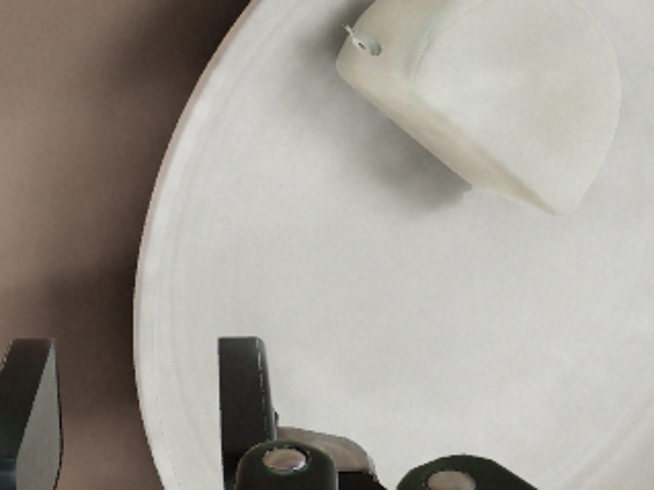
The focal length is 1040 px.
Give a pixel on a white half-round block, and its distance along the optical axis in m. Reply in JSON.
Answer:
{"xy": [519, 121], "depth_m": 0.223}

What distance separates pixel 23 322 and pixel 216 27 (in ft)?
0.25

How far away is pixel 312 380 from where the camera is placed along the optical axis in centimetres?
26.0

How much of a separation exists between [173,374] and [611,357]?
0.14 m

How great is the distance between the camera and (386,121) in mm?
250

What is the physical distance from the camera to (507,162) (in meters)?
0.23

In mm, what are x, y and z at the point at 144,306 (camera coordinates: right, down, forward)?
(-36, 12, 201)

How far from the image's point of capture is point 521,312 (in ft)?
0.95

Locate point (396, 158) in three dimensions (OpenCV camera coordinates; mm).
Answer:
(17, -21, 255)

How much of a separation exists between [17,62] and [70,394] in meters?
0.08

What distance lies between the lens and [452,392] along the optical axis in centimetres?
28.6

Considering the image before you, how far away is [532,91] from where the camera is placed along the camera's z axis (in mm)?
222

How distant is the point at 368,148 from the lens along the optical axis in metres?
0.25

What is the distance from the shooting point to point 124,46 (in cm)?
21.6
